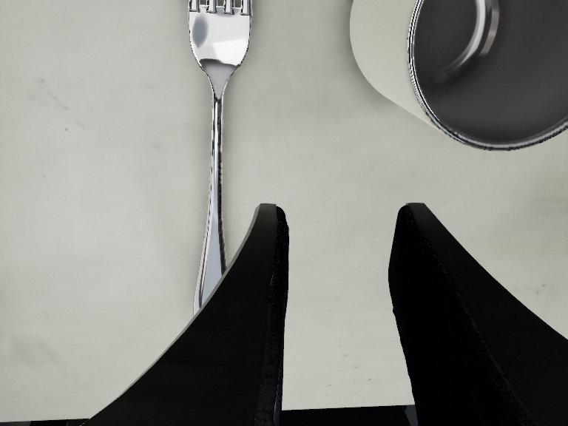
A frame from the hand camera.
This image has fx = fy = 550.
* **depth of the silver fork seen at [214, 24]:** 8.7 in.
* **deeper of point [275, 216] and point [183, 160]:** Point [183, 160].
* **dist the silver fork seen at [214, 24] to point [80, 4]:** 2.0 in.
* **point [184, 278] vs point [63, 72] nearer camera:** Point [63, 72].
* **point [275, 216] distance from point [183, 160]:** 5.8 in.
* **3D dist point [298, 263] to point [78, 361]:** 4.8 in.
* **range to point [80, 4]:** 8.5 in.
* **distance from camera to point [298, 263]:** 10.6 in.
